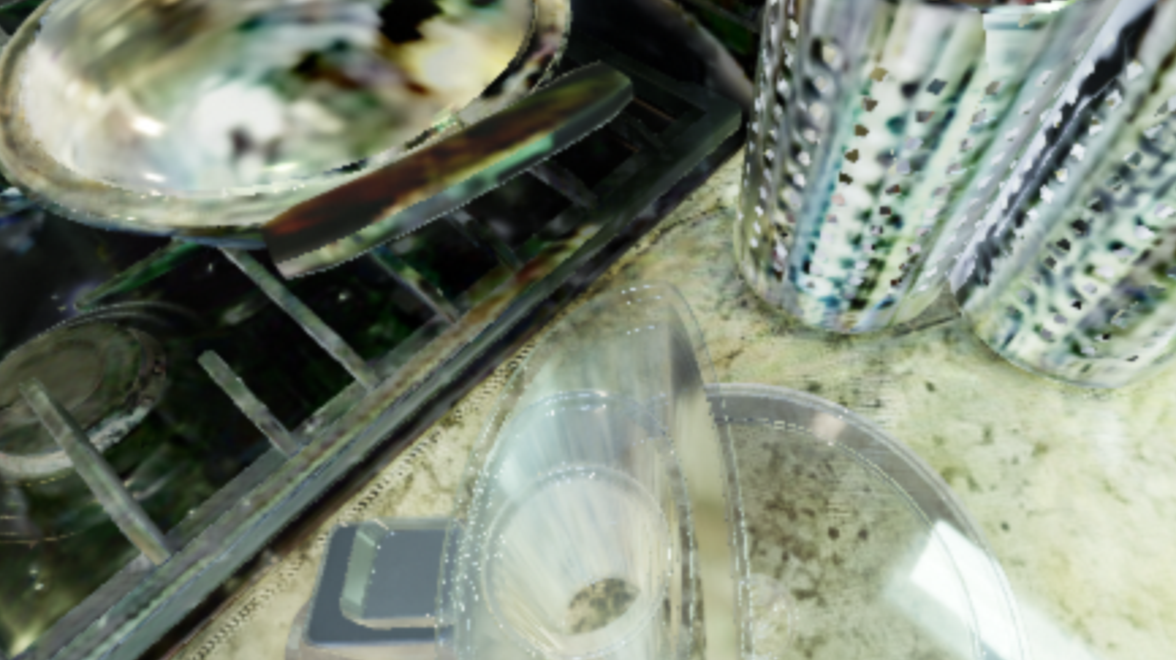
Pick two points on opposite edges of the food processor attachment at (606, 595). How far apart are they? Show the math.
Real span ≈ 8.8 cm
Edge pixels: (339, 607), (751, 589)
Span in the image = sqrt((751 - 339)^2 + (607 - 589)^2) = 412 px
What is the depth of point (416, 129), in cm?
27.1
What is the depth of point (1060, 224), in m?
0.262
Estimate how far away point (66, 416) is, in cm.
27.9
